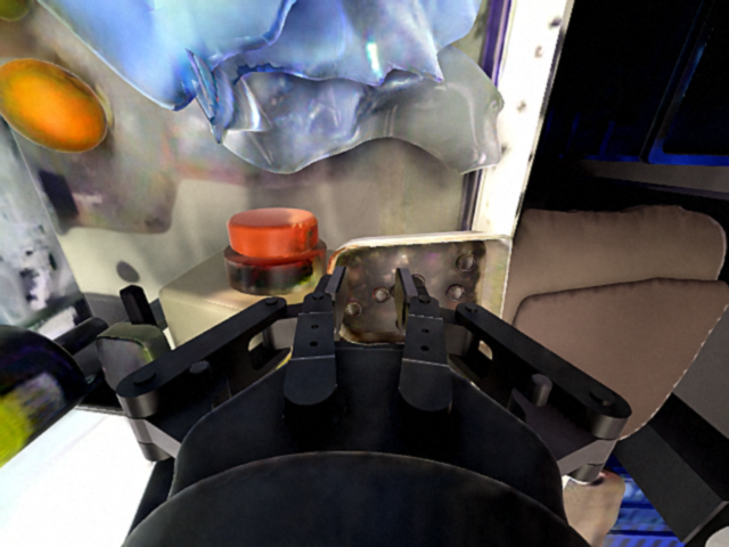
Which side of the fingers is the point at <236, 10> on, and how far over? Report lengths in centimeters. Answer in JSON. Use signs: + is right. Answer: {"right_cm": -6.5}
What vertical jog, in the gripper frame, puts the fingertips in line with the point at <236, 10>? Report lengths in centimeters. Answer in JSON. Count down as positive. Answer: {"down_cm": -13.2}
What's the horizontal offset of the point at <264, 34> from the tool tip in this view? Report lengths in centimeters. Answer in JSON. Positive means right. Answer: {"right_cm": -5.4}
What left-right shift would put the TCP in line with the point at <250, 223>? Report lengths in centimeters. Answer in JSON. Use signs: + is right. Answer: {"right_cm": -8.8}
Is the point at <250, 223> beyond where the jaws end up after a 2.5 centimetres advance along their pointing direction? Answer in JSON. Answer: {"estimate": true}
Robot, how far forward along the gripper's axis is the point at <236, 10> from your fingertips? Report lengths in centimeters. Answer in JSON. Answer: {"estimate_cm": 2.1}
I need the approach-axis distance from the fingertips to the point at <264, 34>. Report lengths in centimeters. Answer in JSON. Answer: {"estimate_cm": 2.6}
